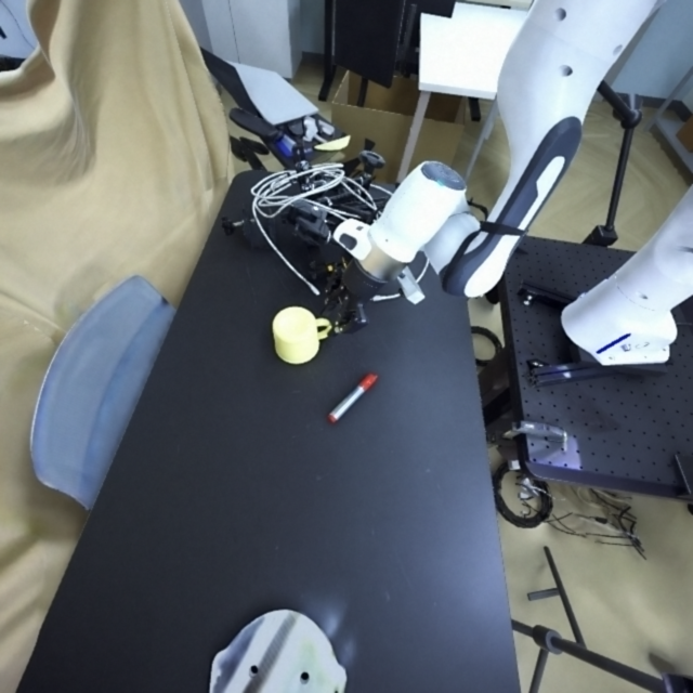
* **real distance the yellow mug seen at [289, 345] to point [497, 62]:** 1.89m.
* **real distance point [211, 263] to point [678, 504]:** 1.91m.
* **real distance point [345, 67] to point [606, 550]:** 2.52m.
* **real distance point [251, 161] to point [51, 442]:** 1.65m.
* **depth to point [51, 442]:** 0.56m.
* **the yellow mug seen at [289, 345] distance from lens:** 0.65m.
